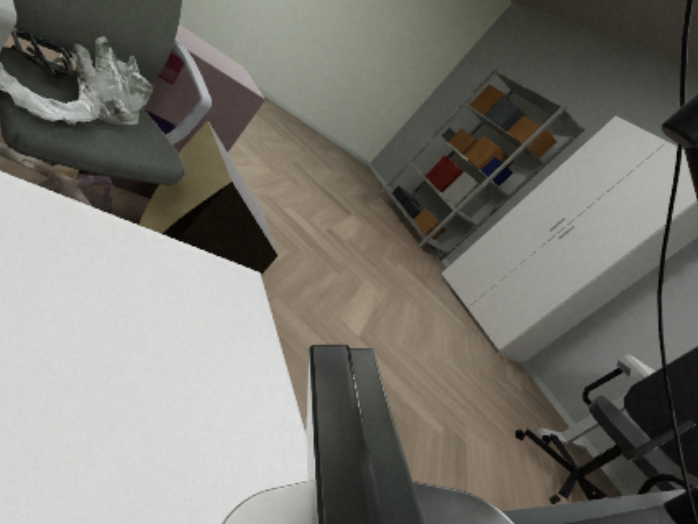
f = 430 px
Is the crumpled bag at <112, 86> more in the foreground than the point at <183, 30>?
Yes
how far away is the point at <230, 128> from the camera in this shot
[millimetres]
About 1699 mm
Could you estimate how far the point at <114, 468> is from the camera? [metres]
About 0.234 m
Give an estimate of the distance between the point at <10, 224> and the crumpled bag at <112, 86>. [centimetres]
About 93.8 cm
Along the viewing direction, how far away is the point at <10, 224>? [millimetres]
About 291 mm
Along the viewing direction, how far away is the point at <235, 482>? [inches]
About 11.3 in
